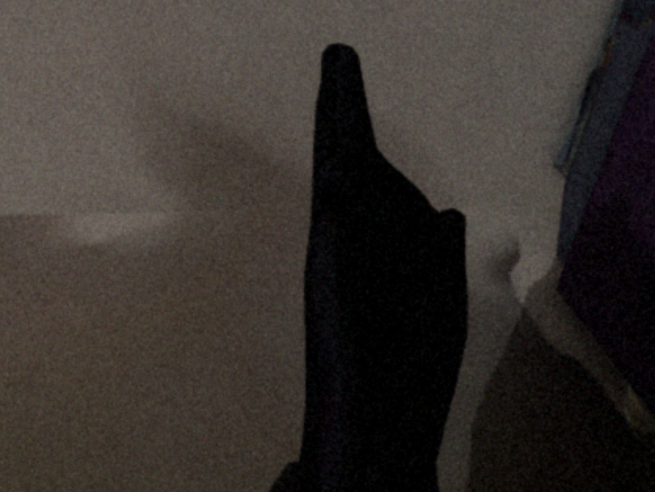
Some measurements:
1. Checking: how far is the point at x=265, y=144 from my camera right now? (in millimeters)
That's 518 mm.
2. Tell me the distance from the camera to the point at x=113, y=144. (in millimeters)
Roughly 534 mm.
3. The point at x=616, y=458 or the point at x=527, y=68, farther from camera?
I'd go with the point at x=527, y=68.
